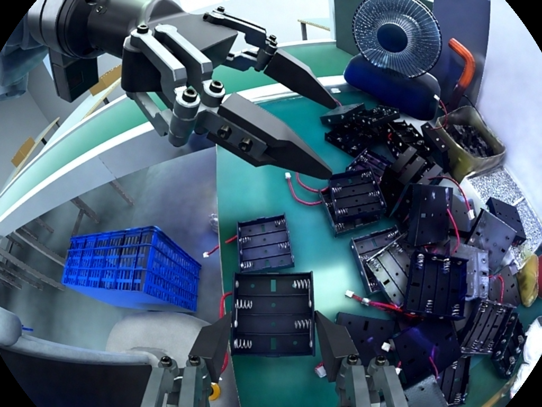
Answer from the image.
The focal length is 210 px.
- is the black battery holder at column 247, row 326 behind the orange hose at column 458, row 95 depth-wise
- No.
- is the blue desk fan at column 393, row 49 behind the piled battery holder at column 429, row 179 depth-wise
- Yes.
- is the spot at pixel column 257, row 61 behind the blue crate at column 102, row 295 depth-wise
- No.
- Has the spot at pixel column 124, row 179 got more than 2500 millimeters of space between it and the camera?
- No.
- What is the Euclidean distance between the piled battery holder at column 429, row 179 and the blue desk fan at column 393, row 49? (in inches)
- 10.6 inches.
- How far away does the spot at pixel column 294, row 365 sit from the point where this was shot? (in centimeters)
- 16.2 centimeters.
